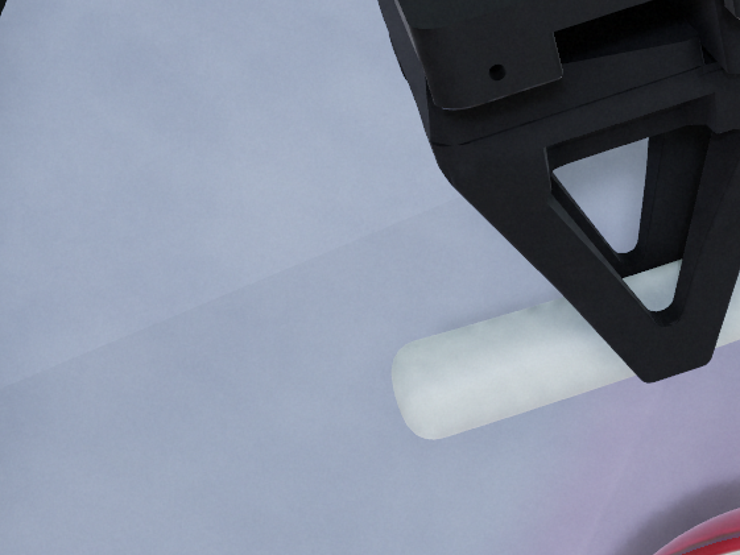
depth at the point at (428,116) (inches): 9.0
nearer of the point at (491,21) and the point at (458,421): point at (491,21)
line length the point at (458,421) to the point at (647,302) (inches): 1.8
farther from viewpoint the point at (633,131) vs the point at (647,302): point at (647,302)
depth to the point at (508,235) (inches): 9.6
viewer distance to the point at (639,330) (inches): 10.7
